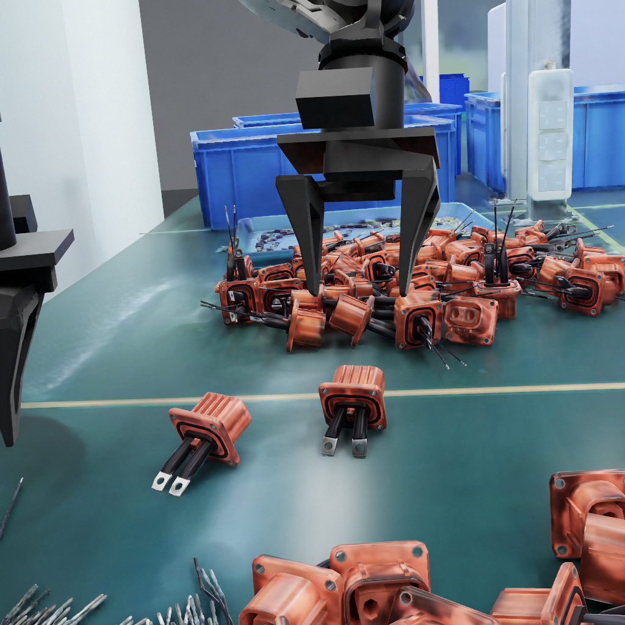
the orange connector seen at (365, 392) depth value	492 millimeters
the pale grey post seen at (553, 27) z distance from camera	1044 millimeters
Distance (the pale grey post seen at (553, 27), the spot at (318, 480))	805 millimeters
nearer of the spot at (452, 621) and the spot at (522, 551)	The spot at (452, 621)
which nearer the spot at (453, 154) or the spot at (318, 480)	The spot at (318, 480)
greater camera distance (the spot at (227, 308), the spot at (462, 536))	The spot at (227, 308)
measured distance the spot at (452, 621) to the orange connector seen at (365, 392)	217 millimeters
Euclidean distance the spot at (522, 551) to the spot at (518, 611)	85 millimeters
